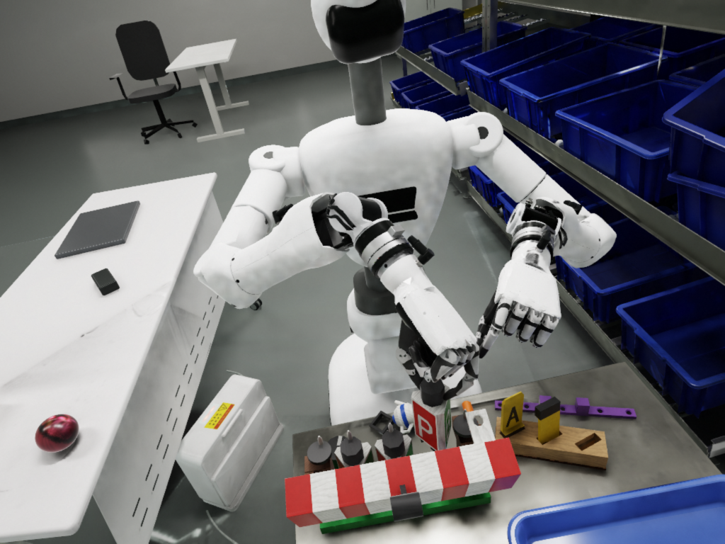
1. From where the camera is, is point (479, 439) the more distant one compared to the rack at pixel (593, 450)?
no
2. If I drew a straight line from the teapot at pixel (398, 418) to point (388, 350), how long would it be? (in cm)
49.5 centimeters
3. What's the camera's distance to the teapot at pixel (398, 418)? (in cm)
75.5 centimeters
